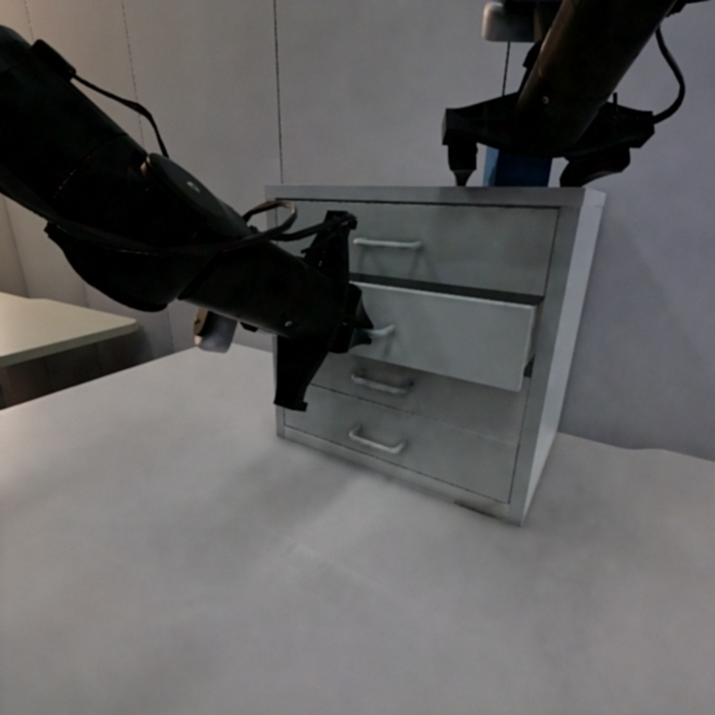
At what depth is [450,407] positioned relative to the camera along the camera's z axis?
478 millimetres

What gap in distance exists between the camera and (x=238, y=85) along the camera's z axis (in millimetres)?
825

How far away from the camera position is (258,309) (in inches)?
10.71

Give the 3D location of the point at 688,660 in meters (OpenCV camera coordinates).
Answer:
(0.258, 0.236, 0.340)

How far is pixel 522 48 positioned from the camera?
58.7cm

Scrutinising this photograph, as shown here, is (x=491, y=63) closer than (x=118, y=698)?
No

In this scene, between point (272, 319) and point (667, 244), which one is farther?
point (667, 244)

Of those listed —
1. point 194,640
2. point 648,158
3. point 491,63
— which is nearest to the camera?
point 194,640

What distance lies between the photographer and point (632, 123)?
32.2 centimetres

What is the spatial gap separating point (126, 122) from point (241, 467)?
91.4 cm

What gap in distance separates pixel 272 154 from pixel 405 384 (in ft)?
1.890

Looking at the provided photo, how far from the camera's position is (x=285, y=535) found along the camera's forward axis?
455mm

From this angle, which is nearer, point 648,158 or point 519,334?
point 519,334

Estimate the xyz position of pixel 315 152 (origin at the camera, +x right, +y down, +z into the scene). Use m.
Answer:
(-0.076, -0.369, 0.785)

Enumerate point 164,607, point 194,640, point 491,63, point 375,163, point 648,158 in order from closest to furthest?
point 194,640, point 164,607, point 648,158, point 491,63, point 375,163

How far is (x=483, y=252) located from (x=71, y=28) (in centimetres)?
121.1

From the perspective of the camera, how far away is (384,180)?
0.736 m

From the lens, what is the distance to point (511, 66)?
0.600 m

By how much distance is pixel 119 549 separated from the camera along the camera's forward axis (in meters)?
0.433

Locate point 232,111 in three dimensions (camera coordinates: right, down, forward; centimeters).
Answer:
(-24.4, -48.0, 85.0)

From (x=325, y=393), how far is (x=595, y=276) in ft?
1.361

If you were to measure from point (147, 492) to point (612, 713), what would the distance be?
485mm

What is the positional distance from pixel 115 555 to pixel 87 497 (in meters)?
0.115
